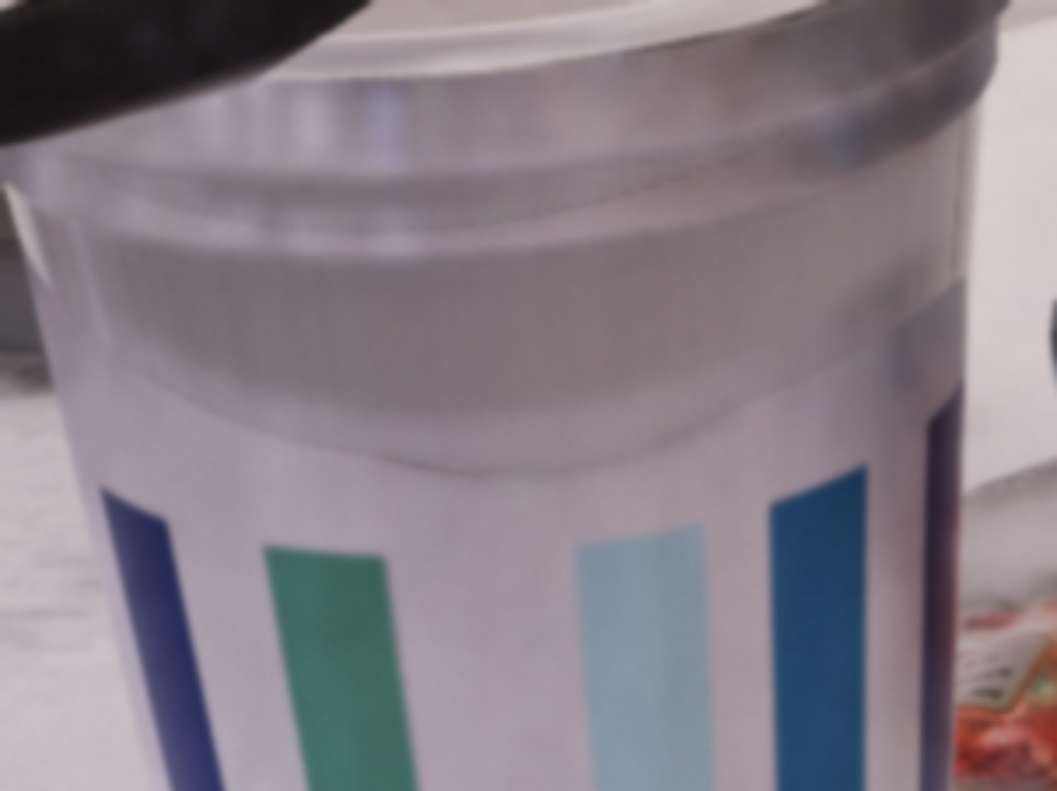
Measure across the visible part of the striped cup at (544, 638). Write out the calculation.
Physical span ≈ 7.2 cm
Edges: (112, 624), (958, 652)
Span in pixels = √((958 − 112)² + (652 − 624)²) = 846 px
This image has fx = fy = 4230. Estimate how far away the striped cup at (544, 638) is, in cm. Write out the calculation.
Distance from the camera = focal length × physical span / span in pixels = 4230 × 7.2 / 846 = 36.0 cm
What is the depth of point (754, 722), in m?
0.350
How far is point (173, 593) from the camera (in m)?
0.350
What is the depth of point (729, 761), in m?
0.350
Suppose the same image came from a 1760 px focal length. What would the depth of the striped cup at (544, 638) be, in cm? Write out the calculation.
Distance from the camera = focal length × physical span / span in pixels = 1760 × 7.2 / 846 = 15.0 cm
